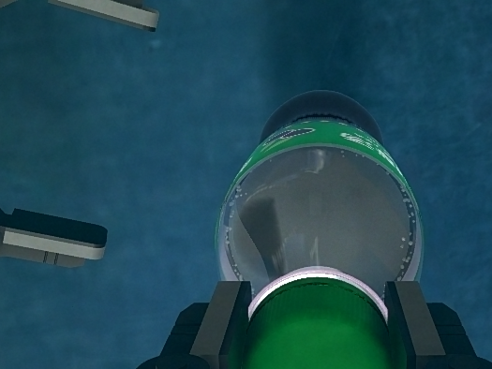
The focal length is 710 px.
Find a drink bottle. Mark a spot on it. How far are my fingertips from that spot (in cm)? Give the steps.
Where the fingertips would meet: at (318, 334), depth ≈ 15.3 cm
Drink bottle: at (315, 154), depth ≈ 19.7 cm
Forward = object depth - fingertip depth = 19.7 - 15.3 = 4.4 cm
Right of the fingertips ≈ 0.0 cm
Down from the fingertips ≈ -4.3 cm
Total distance = √(forward² + right² + down²) = √(4.4² + 0.0² + (-4.3)²) = 6.2 cm
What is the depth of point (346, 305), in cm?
13.7
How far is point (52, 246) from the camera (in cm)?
27.8
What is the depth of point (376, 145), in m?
0.23
